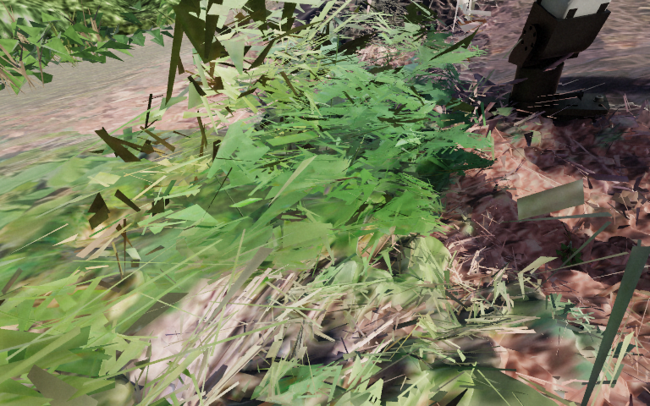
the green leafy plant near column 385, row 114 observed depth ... 226 mm
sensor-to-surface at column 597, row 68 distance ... 654 mm
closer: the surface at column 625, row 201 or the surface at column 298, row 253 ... the surface at column 298, row 253
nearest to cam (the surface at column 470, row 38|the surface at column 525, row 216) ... the surface at column 525, row 216
